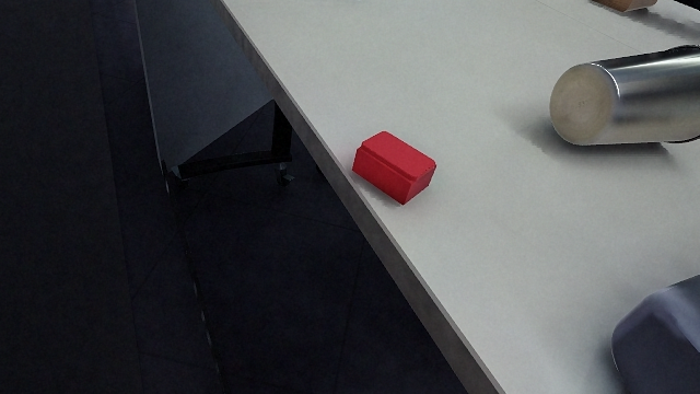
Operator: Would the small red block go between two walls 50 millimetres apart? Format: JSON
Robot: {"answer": true}
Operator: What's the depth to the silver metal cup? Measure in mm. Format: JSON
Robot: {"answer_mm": 219}
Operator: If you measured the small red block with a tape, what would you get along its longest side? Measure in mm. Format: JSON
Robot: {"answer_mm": 36}
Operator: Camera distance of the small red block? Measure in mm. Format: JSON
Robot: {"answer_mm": 174}
